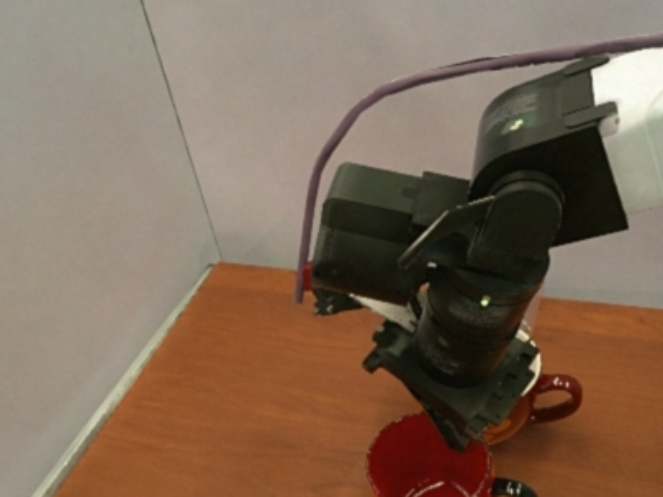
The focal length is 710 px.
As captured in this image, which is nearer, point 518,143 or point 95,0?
point 518,143

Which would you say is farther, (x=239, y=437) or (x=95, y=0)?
(x=95, y=0)

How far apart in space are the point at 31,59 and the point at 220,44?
207mm

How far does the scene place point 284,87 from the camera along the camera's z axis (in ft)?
2.607

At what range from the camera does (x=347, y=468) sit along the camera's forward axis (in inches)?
25.14

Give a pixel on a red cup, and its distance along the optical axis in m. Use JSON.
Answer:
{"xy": [410, 476], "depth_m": 0.571}

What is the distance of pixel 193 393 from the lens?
2.433 ft

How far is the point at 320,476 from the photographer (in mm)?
635

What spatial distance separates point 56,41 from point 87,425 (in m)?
0.399

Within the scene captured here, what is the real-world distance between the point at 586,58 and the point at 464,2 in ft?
1.118

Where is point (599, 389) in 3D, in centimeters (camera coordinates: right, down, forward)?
(24.8, 13.3, 67.2)

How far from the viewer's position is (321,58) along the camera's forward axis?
2.485 ft

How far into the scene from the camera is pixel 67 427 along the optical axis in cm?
74.4

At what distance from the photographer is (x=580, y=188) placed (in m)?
0.330

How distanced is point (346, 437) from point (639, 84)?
17.43 inches

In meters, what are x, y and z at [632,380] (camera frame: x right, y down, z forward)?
(0.279, 0.124, 0.676)

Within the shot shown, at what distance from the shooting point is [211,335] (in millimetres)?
811

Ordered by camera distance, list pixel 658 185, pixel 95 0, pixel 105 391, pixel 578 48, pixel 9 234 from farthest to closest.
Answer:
pixel 105 391
pixel 95 0
pixel 9 234
pixel 578 48
pixel 658 185
